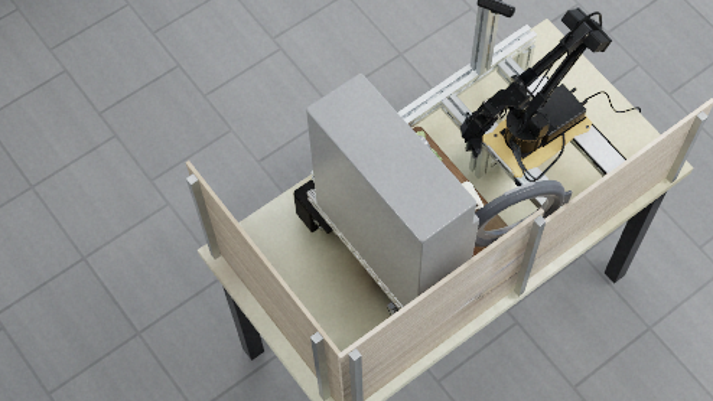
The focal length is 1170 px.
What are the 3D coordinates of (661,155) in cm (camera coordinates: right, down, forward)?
(70.7, -10.6, 268.4)

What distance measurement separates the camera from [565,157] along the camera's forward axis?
2917mm

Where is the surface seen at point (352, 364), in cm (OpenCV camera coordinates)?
(-0.7, 32.4, 230.8)

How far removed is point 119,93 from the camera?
3.855 m

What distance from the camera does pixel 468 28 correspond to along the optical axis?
3.949m

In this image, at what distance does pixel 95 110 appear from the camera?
3.827 m

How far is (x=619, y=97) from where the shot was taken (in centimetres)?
299.2

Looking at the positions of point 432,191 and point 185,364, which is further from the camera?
point 185,364

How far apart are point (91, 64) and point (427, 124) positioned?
143.2cm

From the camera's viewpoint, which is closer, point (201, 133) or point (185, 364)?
point (185, 364)

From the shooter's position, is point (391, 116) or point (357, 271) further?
point (357, 271)

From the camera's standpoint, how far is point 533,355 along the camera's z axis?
3.434m

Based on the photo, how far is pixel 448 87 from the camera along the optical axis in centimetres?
283.5

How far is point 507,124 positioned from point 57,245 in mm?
1628

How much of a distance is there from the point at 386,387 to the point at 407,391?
0.746 m

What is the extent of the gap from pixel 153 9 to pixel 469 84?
1536mm

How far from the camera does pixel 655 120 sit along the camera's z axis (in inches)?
148.86
